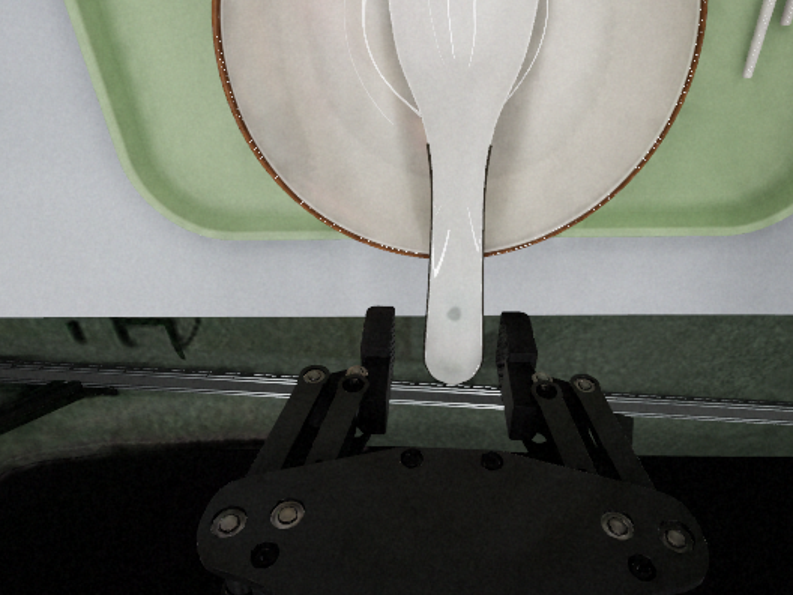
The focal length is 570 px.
How close are the fingertips to the white soup spoon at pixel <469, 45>, distance-wise? A rough figure will do.
Answer: Around 9 cm.
Which way to the white chopstick at pixel <766, 8> from the tool tip, left or right?
Answer: Right.
In 3D, how far are the fingertips from the spot at pixel <400, 215>? A rough figure will do.
Answer: Around 4 cm.
What's the lateral misalignment of the spot at pixel <748, 289> relative to the jaws? A rough figure will do.
Answer: 13 cm right.
How far must I push the gripper forward so the fingertips line up with the spot at pixel <748, 289>? A rough figure will do.
Answer: Around 8 cm.
Looking at the image, does the spot at pixel <400, 83> sit to the right of the end effector? Reply YES or NO.
Answer: NO.
